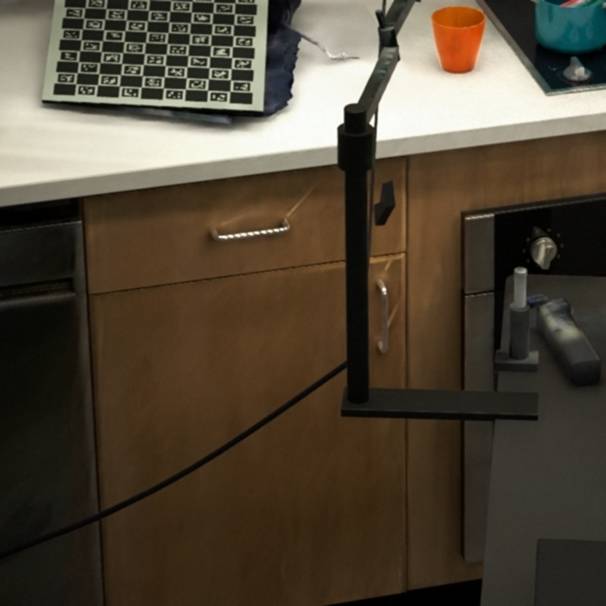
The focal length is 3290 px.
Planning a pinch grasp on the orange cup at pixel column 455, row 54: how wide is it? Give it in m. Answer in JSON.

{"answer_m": 0.07}

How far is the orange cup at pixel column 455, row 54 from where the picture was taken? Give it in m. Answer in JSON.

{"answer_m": 4.72}

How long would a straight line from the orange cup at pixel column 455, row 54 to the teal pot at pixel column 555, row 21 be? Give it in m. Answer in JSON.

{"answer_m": 0.16}

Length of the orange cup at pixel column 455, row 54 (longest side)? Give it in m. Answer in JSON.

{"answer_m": 0.10}

